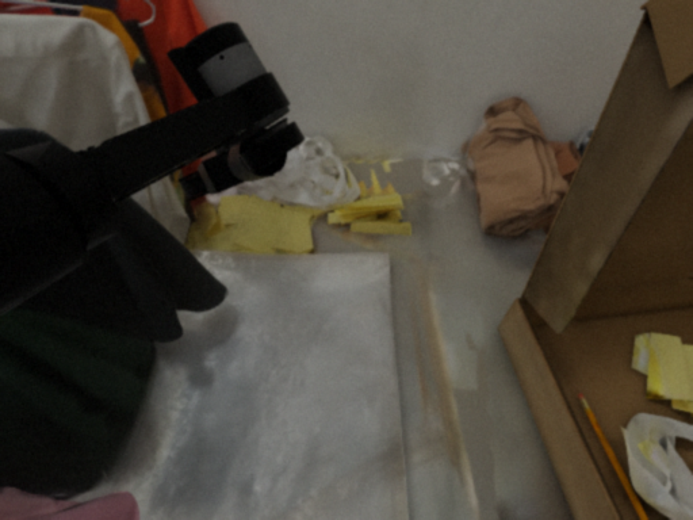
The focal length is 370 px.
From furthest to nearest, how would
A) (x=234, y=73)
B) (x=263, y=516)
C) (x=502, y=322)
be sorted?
(x=502, y=322), (x=263, y=516), (x=234, y=73)

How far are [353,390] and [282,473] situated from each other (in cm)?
12.9

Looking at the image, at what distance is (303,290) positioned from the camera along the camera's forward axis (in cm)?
59.1

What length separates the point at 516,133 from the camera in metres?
0.66

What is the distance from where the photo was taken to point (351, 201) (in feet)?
2.30

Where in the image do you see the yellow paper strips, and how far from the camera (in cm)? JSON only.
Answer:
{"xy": [351, 214], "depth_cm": 67.8}

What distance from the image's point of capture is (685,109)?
247mm

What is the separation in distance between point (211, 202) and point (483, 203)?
0.50m

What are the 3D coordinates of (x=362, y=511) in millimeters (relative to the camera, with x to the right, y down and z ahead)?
(17, 280, 417)

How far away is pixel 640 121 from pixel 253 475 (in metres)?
0.51

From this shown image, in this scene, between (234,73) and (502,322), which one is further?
(502,322)

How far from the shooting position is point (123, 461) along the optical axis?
1.447ft

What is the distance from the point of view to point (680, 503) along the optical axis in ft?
1.34

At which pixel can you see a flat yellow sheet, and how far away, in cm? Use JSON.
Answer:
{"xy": [295, 239], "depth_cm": 65.3}

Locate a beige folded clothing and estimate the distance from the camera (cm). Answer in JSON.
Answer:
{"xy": [521, 182], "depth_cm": 61.1}

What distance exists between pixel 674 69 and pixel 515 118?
0.45 m

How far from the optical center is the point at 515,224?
63.1cm

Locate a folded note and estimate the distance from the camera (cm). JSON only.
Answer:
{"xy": [667, 351], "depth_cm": 49.7}

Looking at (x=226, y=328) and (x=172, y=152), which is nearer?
(x=172, y=152)

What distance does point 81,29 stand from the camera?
363mm

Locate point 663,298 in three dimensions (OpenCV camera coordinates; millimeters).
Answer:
(453, 55, 534)
